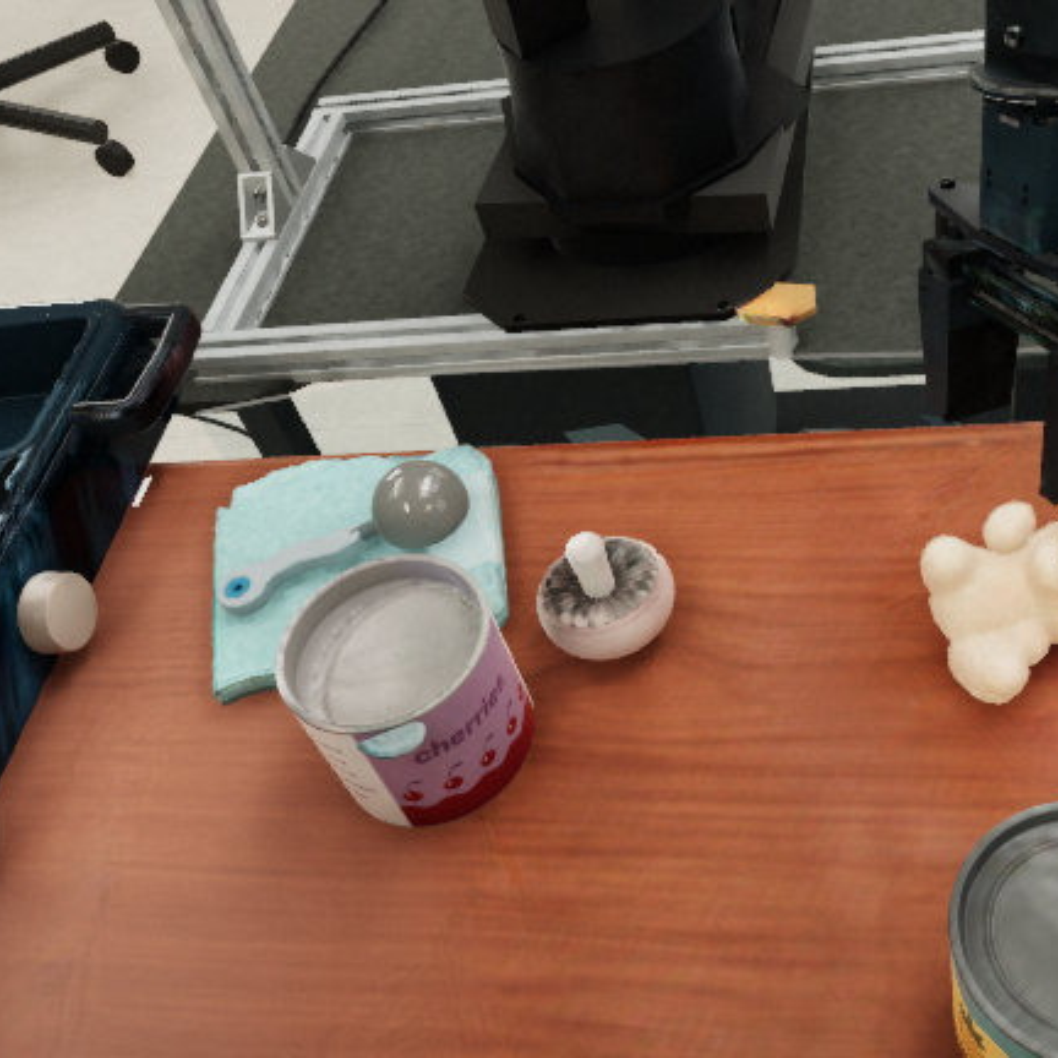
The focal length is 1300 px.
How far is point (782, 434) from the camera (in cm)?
49.5
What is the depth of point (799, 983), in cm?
35.3
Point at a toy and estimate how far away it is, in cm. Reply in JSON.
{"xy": [1015, 591], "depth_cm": 39.2}
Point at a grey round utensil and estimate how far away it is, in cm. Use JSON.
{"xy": [434, 508], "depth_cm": 46.2}
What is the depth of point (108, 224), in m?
2.00
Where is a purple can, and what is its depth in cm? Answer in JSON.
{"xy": [464, 755], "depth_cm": 38.6}
